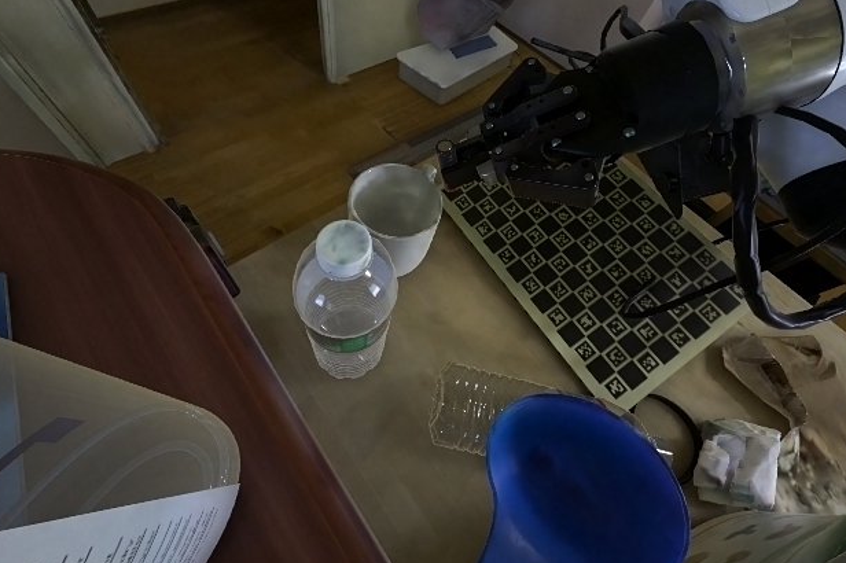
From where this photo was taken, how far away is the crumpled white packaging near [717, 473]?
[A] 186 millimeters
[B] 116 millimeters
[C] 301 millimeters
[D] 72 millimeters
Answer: C
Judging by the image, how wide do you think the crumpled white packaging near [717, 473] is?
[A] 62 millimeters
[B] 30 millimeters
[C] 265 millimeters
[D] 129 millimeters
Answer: A
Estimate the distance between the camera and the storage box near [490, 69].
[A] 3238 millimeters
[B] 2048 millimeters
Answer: B
